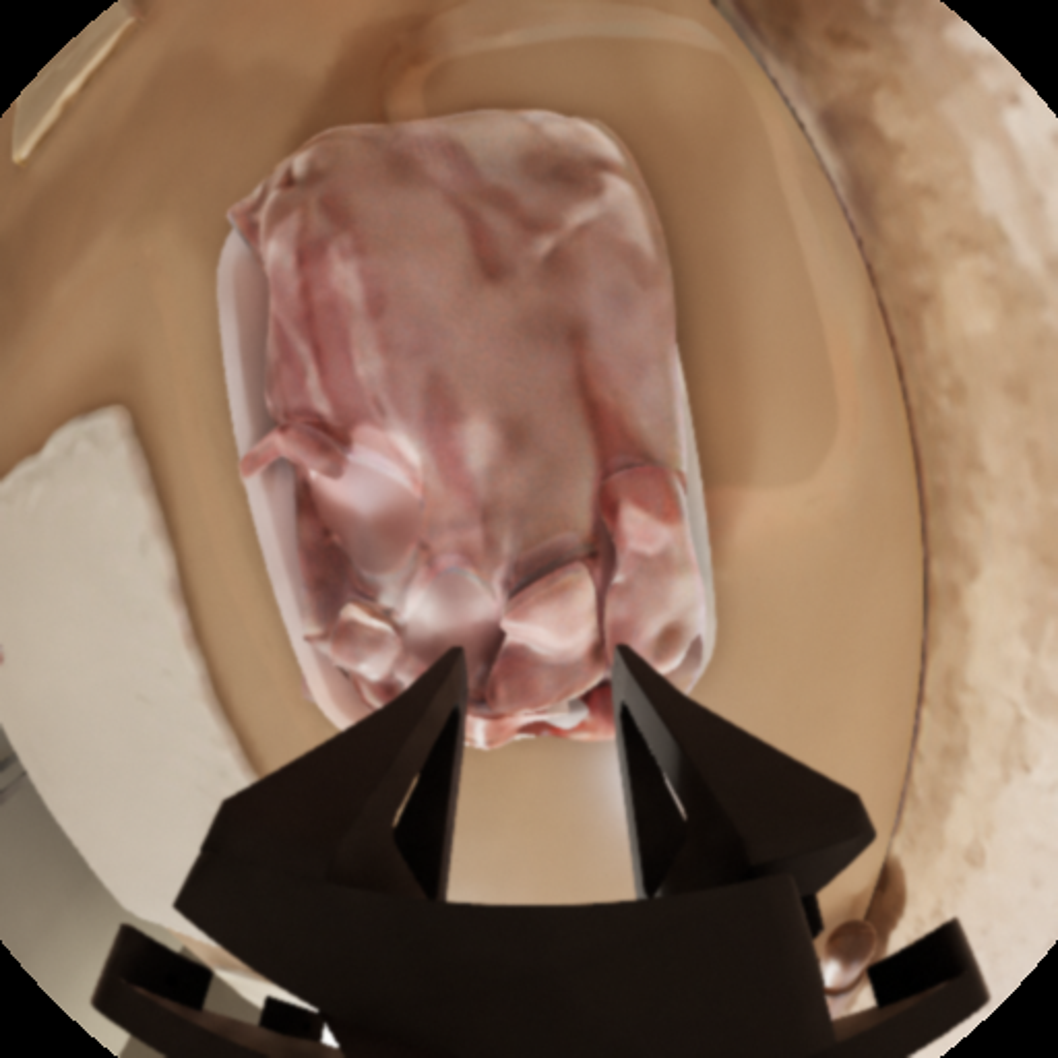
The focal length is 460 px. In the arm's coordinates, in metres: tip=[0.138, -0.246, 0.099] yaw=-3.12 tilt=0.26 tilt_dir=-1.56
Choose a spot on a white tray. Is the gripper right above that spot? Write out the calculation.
White tray: pixel (337, 703)
Spot straight below the gripper: (539, 647)
Error right in the image ≈ -0.071 m
Error up in the image ≈ -0.029 m
Image right, in the arm's axes = (cos(yaw), sin(yaw)) = (cos(-3.12), sin(-3.12)) = (-1.000, -0.022)
Image up, in the arm's axes = (-sin(yaw), cos(yaw)) = (0.022, -1.000)
Move = error right · image right + error up · image up = -0.071 · (-1.000, -0.022) + (-0.029) · (0.022, -1.000) = (0.070, 0.031) m
Target = tip + move = (0.138, -0.246) + (0.070, 0.031) = (0.208, -0.215) m
Distance to move = √(0.070² + 0.031²) = 0.077 m
Lined up (within 0.02 m)? 0.077 ≥ 0.02, so no
